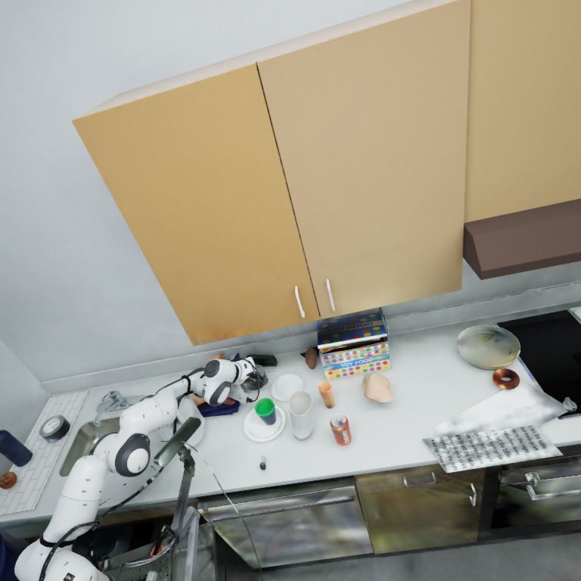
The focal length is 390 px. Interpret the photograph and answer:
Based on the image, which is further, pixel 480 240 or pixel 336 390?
pixel 336 390

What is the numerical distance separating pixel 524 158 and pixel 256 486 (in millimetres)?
1336

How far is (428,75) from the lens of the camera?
2.920 feet

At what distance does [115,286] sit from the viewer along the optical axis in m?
1.649

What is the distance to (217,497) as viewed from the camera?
148.2 cm

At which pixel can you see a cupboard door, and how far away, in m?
[424, 520], 1.648 m

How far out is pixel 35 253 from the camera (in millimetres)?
1546

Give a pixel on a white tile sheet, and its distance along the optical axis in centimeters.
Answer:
[26, 480], 166.0 centimeters

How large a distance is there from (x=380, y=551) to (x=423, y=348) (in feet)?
3.173

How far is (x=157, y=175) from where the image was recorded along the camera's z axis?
1018 mm

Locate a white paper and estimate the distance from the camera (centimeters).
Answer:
[521, 406], 141.3 centimeters

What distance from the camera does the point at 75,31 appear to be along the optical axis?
1.114 m

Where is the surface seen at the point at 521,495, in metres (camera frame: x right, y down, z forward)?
(0.884, 0.783, 1.511)

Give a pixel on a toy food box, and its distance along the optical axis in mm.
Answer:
[363, 353], 1618 mm

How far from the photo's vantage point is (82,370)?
6.400ft

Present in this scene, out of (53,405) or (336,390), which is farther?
(53,405)

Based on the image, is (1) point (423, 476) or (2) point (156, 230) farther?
(1) point (423, 476)

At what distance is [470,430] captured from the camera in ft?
4.566

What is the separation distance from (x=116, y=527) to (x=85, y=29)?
220.8 cm

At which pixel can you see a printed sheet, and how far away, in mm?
(446, 452), 1348 mm

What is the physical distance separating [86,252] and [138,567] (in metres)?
1.174

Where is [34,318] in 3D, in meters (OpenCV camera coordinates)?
(-1.130, 0.122, 1.742)
